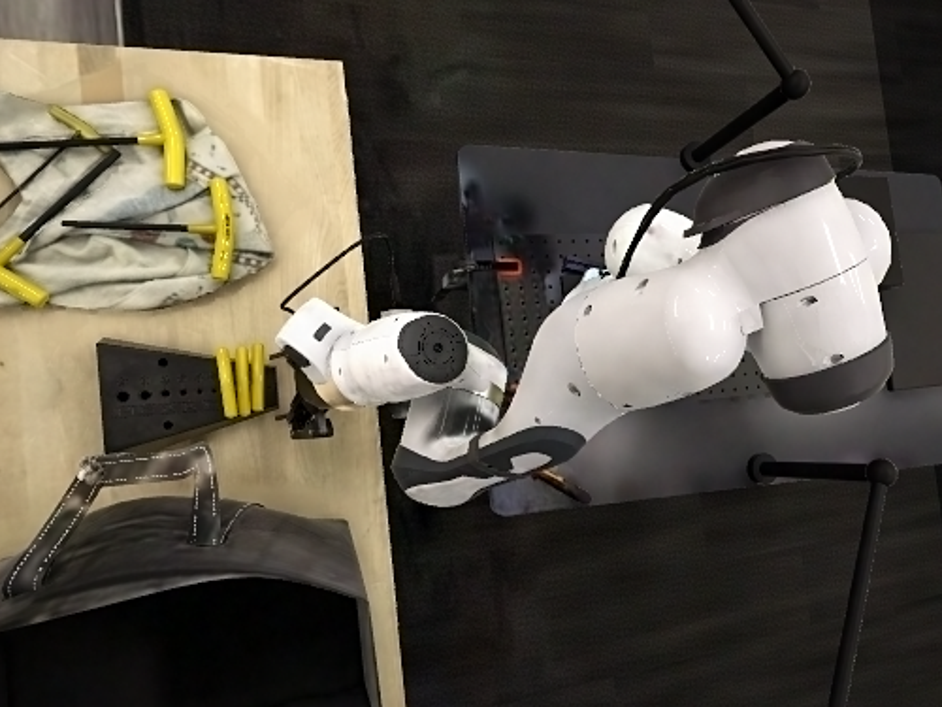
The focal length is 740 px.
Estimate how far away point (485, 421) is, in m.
0.78
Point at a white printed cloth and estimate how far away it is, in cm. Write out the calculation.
Location: (102, 278)
Opposite edges: (66, 305), (237, 168)
Apparent size = sqrt((237 - 66)^2 + (305 - 168)^2) = 219 px
Actual size: about 26.2 cm
Distance = focal length * actual size / apparent size = 740 * 26.2 / 219 = 88.5 cm
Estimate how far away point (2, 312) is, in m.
0.87
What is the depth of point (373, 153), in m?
1.92
